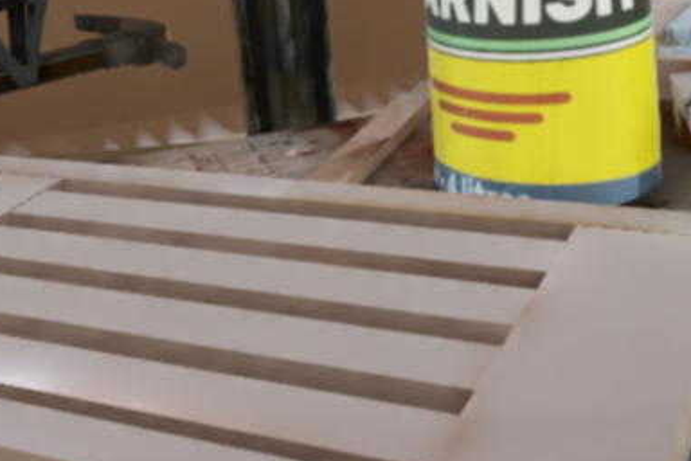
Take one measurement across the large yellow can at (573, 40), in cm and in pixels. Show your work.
Actual size ≈ 15.2 cm
Endpoints: (428, 48), (653, 36)
Size in pixels = √((653 - 428)² + (48 - 36)²) = 225 px
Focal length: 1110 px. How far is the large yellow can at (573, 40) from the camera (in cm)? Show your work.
Depth = focal length · actual size / size in pixels = 1110 · 15.2 / 225 = 75.0 cm
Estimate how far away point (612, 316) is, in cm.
56.8
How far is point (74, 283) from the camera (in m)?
0.705
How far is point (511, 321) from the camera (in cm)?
57.6
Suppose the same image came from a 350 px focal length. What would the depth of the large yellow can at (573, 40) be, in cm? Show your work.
Depth = focal length · actual size / size in pixels = 350 · 15.2 / 225 = 23.6 cm
